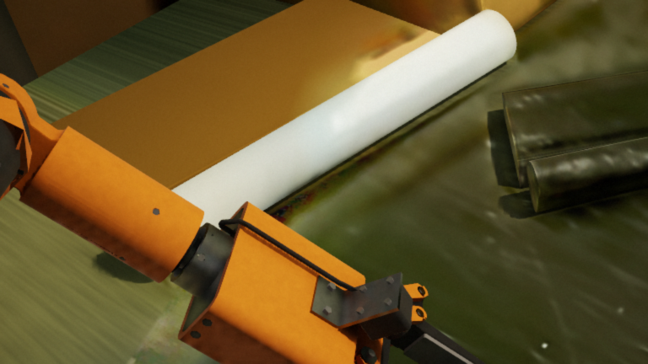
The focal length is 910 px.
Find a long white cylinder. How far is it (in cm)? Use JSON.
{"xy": [476, 47], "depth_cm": 102.5}
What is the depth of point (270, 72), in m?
1.097
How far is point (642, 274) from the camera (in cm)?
75.6
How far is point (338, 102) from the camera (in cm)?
96.3
